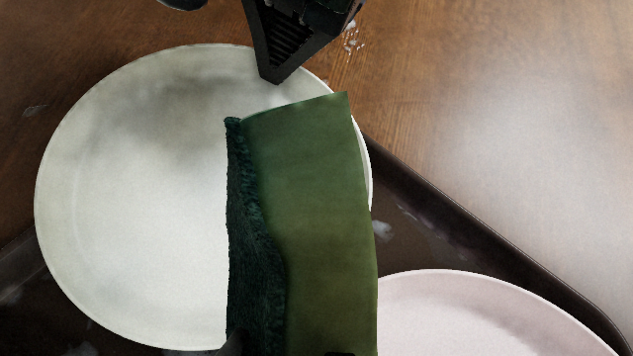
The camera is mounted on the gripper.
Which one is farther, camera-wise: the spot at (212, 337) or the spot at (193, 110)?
The spot at (193, 110)

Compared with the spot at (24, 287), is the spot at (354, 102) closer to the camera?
No

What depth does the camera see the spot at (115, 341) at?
21.0 centimeters

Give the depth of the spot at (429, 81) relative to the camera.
30.2 centimeters

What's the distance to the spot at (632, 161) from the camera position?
27.1 centimeters

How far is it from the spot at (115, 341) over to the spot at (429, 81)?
26.9 centimeters

